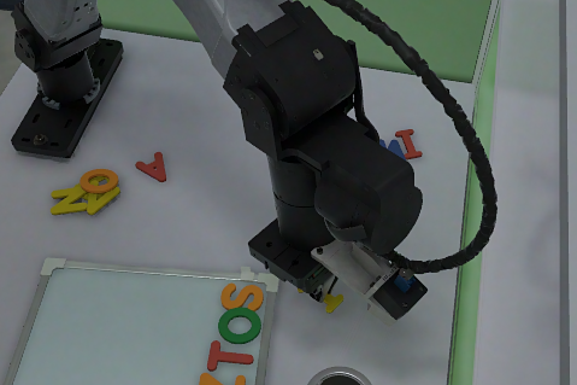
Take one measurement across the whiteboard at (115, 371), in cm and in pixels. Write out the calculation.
Real size ≈ 24.4 cm
Opposite edges: (9, 366), (264, 379)
Apparent size = sqrt((264 - 9)^2 + (379 - 366)^2) = 255 px
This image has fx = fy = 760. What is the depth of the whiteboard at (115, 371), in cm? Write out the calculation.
Distance from the camera = focal length * real size / apparent size = 760 * 24.4 / 255 = 72.7 cm
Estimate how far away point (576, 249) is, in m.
0.349
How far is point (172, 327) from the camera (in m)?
0.763
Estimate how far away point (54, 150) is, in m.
0.879
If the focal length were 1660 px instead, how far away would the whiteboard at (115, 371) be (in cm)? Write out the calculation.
Distance from the camera = focal length * real size / apparent size = 1660 * 24.4 / 255 = 158.8 cm
